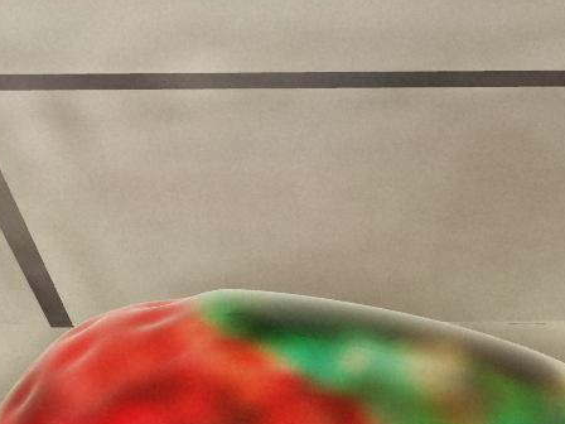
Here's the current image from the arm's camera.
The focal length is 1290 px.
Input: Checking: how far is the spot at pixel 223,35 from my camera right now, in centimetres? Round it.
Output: Looks like 6 cm.
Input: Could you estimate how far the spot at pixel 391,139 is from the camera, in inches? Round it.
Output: Roughly 3 in.
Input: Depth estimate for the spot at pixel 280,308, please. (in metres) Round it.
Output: It's 0.06 m away.
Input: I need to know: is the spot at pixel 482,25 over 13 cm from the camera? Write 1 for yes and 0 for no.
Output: 0
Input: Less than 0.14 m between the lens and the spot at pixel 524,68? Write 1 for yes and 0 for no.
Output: 1
